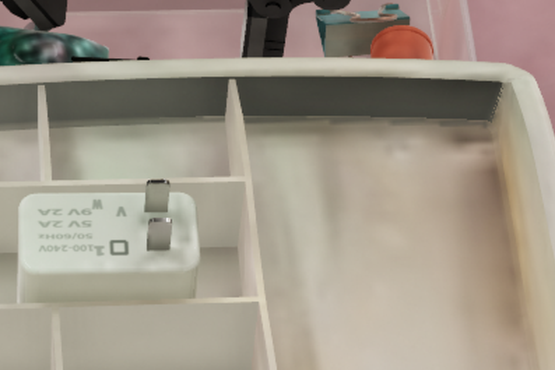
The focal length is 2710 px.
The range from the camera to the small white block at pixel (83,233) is 74.0 centimetres.
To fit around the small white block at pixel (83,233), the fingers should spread 3.0 centimetres.
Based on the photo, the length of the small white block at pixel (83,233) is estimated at 4.9 centimetres.
